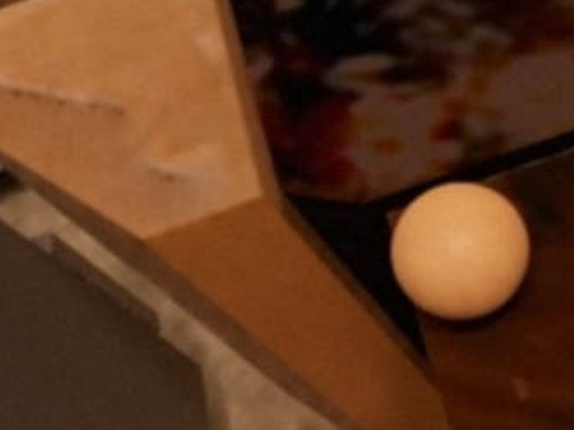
- the ball seen at [456, 262] depth value: 37.3 cm
- depth reading for pixel [91, 387]: 73.7 cm
- real distance pixel [63, 319] to pixel [82, 49]: 24.1 cm
- pixel [63, 319] to pixel [169, 6] depth separation: 19.7 cm
- sensor-to-pixel [82, 49] distance: 54.8 cm
- pixel [281, 228] distance from viewpoint: 49.2 cm
